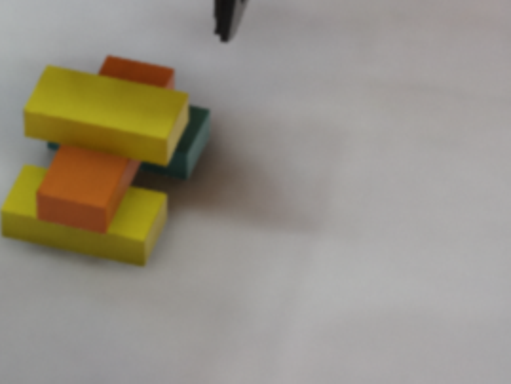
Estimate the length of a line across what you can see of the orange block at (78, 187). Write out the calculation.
Physical size: about 3.2 cm
Opposite edges: (42, 180), (123, 197)
Size in the image = sqrt((123 - 42)^2 + (197 - 180)^2) = 83 px
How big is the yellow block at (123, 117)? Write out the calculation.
Physical size: about 6.2 cm
Opposite edges: (28, 99), (184, 130)
Size in the image = sqrt((184 - 28)^2 + (130 - 99)^2) = 159 px
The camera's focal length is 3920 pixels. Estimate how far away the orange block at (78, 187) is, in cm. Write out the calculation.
Depth = focal length * physical size / size in the image = 3920 * 3.2 / 83 = 151.1 cm
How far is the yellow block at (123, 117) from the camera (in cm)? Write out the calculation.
Depth = focal length * physical size / size in the image = 3920 * 6.2 / 159 = 152.9 cm
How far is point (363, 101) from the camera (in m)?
1.600
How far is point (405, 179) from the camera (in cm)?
156.3
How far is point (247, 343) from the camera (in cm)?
149.2
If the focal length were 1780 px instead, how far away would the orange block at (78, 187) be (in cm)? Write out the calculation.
Depth = focal length * physical size / size in the image = 1780 * 3.2 / 83 = 68.6 cm
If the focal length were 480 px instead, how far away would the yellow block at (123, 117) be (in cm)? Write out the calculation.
Depth = focal length * physical size / size in the image = 480 * 6.2 / 159 = 18.7 cm
